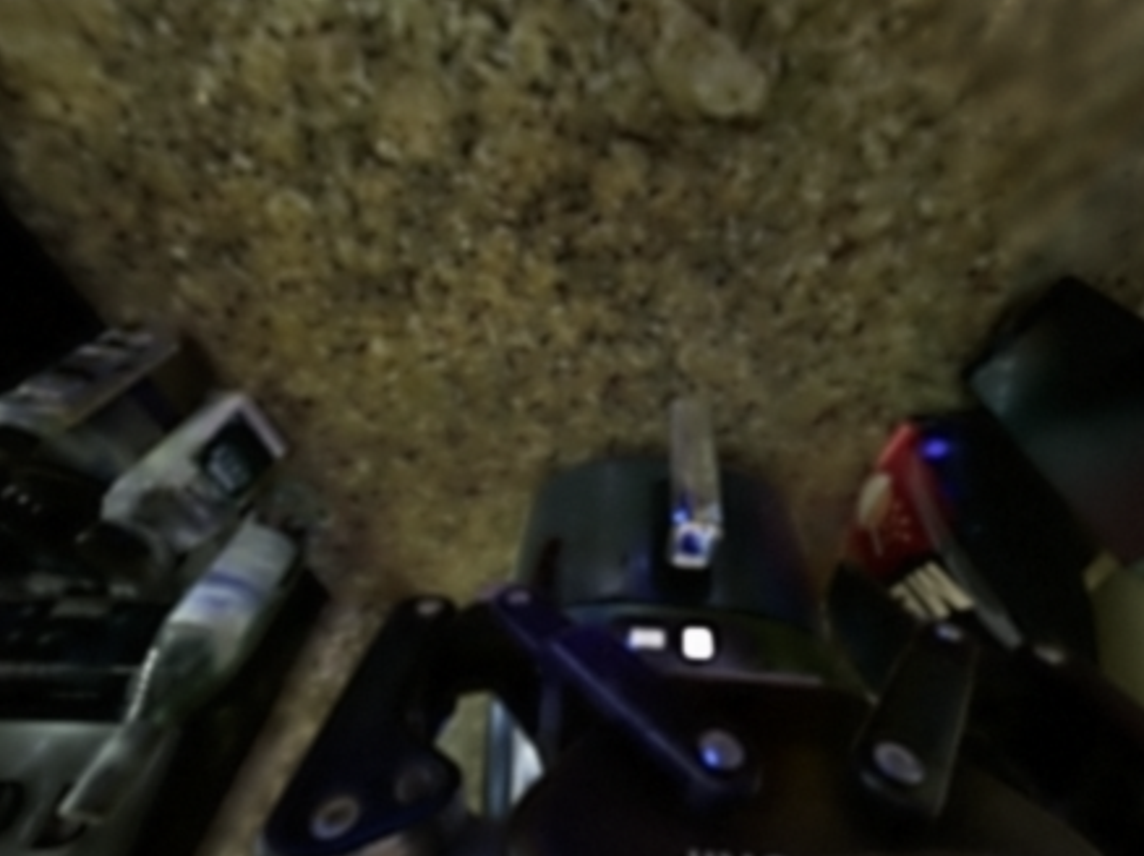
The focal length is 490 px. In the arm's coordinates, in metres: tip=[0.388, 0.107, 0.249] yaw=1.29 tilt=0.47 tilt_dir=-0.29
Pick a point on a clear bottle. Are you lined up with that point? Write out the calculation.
Clear bottle: pixel (199, 648)
Going straight down, the gripper lands at: (669, 277)
Error right in the image ≈ -0.344 m
Error up in the image ≈ -0.256 m
Image right, in the arm's axes = (cos(yaw), sin(yaw)) = (cos(1.29), sin(1.29)) = (0.277, 0.961)
Image up, in the arm's axes = (-sin(yaw), cos(yaw)) = (-0.961, 0.277)
Move = error right × image right + error up × image up = -0.344 × (0.277, 0.961) + (-0.256) × (-0.961, 0.277) = (0.151, -0.401) m
Goal = tip + move = (0.388, 0.107) + (0.151, -0.401) = (0.539, -0.294) m
Distance to move = √(0.151² + (-0.401)²) = 0.428 m
Lined up (within 0.02 m)? 0.428 ≥ 0.02, so no
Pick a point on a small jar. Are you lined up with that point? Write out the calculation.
Small jar: pixel (100, 361)
Going straight down, the gripper lands at: (669, 277)
Error right in the image ≈ -0.402 m
Error up in the image ≈ -0.073 m
Image right, in the arm's axes = (cos(yaw), sin(yaw)) = (cos(1.29), sin(1.29)) = (0.277, 0.961)
Image up, in the arm's axes = (-sin(yaw), cos(yaw)) = (-0.961, 0.277)
Move = error right × image right + error up × image up = -0.402 × (0.277, 0.961) + (-0.073) × (-0.961, 0.277) = (-0.041, -0.407) m
Goal = tip + move = (0.388, 0.107) + (-0.041, -0.407) = (0.347, -0.300) m
Distance to move = √((-0.041)² + (-0.407)²) = 0.409 m
Lined up (within 0.02 m)? 0.409 ≥ 0.02, so no
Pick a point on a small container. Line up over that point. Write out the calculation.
Small container: pixel (220, 444)
Going straight down, the gripper lands at: (669, 277)
Error right in the image ≈ -0.361 m
Error up in the image ≈ -0.155 m
Image right, in the arm's axes = (cos(yaw), sin(yaw)) = (cos(1.29), sin(1.29)) = (0.277, 0.961)
Image up, in the arm's axes = (-sin(yaw), cos(yaw)) = (-0.961, 0.277)
Move = error right × image right + error up × image up = -0.361 × (0.277, 0.961) + (-0.155) × (-0.961, 0.277) = (0.049, -0.390) m
Goal = tip + move = (0.388, 0.107) + (0.049, -0.390) = (0.437, -0.283) m
Distance to move = √(0.049² + (-0.390)²) = 0.393 m
Lined up already (within 0.02 m)? 0.393 ≥ 0.02, so no
